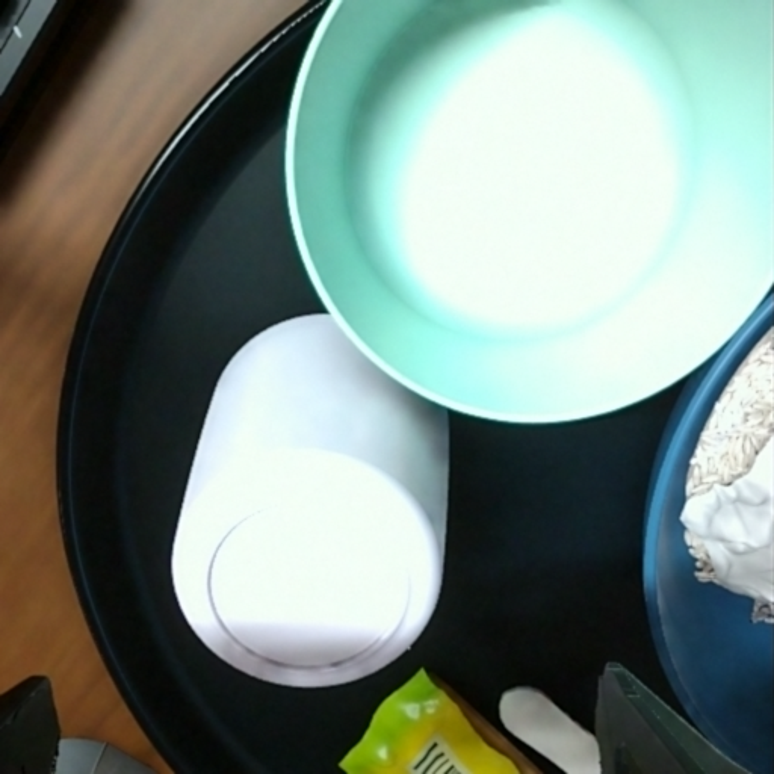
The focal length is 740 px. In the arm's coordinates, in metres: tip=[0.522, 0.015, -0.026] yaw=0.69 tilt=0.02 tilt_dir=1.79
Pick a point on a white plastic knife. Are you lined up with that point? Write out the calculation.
White plastic knife: at (573, 744)
Where the gripper would land: (341, 579)
Gap right in the image ≈ 0.078 m
Gap up in the image ≈ -0.121 m
Image right, in the arm's axes = (cos(yaw), sin(yaw)) = (cos(0.69), sin(0.69)) = (0.771, 0.637)
Image up, in the arm's axes = (-sin(yaw), cos(yaw)) = (-0.637, 0.771)
Move = gap right × image right + gap up × image up = 0.078 × (0.771, 0.637) + (-0.121) × (-0.637, 0.771) = (0.137, -0.044) m
New position = tip + move = (0.522, 0.015) + (0.137, -0.044) = (0.659, -0.029) m
Length of the move = √(0.137² + (-0.044)²) = 0.144 m
Lined up (within 0.02 m)? 0.144 ≥ 0.02, so no
